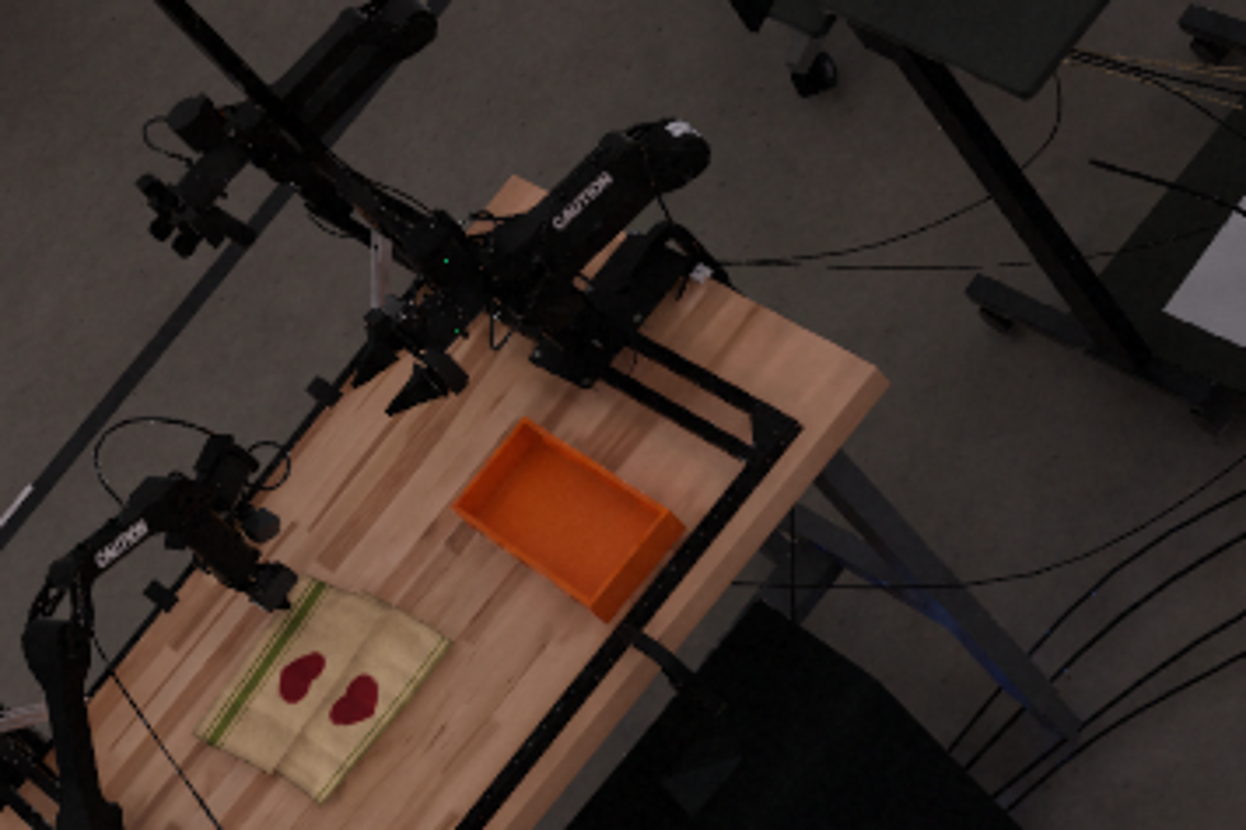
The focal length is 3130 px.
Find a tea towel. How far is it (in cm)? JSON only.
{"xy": [306, 681], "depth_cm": 405.0}
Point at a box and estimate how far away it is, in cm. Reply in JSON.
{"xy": [600, 565], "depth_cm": 385.3}
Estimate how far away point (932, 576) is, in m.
4.035
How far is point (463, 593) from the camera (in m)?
3.977
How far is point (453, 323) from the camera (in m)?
3.892
